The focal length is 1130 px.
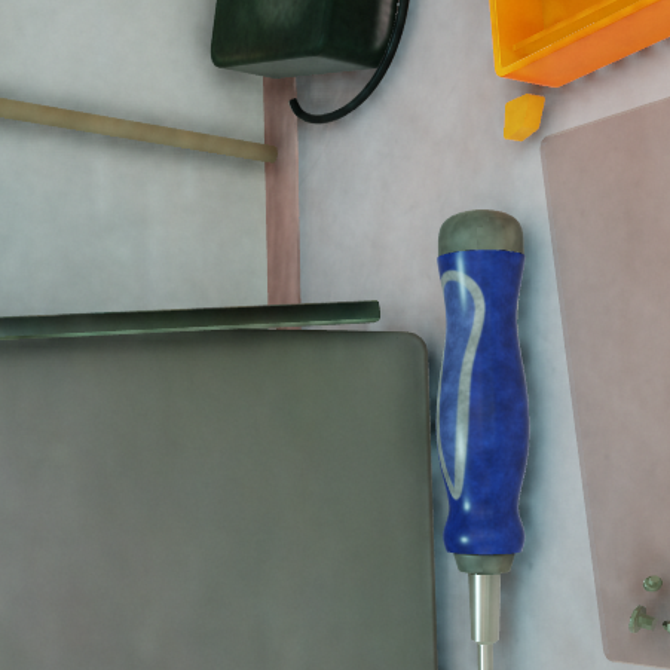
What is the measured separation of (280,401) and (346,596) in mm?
58

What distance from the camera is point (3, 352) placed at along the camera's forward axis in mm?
304

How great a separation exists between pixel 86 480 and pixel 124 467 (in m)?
0.010

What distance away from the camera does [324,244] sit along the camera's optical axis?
1.264 feet

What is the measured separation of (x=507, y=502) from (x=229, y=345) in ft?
0.293

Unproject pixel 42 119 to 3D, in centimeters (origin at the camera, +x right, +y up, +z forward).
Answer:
(-9.3, 6.8, 36.8)

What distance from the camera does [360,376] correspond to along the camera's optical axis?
324mm

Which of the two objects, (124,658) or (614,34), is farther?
(124,658)

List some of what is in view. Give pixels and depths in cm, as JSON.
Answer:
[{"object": "thin wooden stick", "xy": [75, 118], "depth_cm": 37.3}, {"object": "blue screwdriver", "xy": [480, 508], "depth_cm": 28.3}]

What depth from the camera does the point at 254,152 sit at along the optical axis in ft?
1.338

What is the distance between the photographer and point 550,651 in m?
0.286

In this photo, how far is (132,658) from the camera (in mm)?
300

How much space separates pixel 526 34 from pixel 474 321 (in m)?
0.075

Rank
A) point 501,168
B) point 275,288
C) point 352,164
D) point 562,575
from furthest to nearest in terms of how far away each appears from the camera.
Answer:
point 275,288, point 352,164, point 501,168, point 562,575

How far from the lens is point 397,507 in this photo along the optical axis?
1.053 ft

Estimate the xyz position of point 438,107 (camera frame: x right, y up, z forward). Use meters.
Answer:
(0.031, 0.067, 0.338)

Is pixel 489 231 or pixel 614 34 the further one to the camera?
pixel 489 231

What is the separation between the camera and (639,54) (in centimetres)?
27.4
